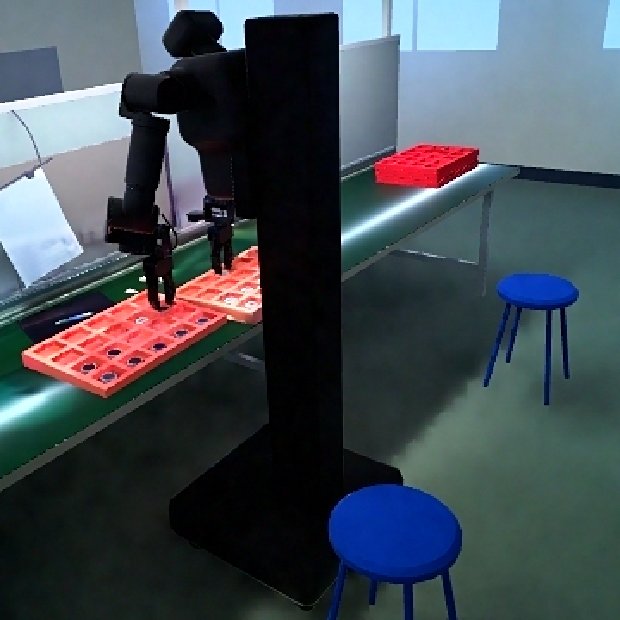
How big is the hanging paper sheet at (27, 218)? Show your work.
Actual span ~ 29.0 cm
Endpoints: (10, 186), (55, 268)
Span in pixels = sqrt((55 - 10)**2 + (268 - 186)**2) = 94 px
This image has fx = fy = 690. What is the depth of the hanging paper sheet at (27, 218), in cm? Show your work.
Depth = focal length * actual span / span in pixels = 690 * 29.0 / 94 = 212.9 cm
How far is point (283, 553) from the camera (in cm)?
194.7
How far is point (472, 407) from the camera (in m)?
2.942
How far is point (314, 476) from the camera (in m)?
2.013
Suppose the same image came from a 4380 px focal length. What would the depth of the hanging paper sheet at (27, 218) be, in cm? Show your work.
Depth = focal length * actual span / span in pixels = 4380 * 29.0 / 94 = 1351.3 cm
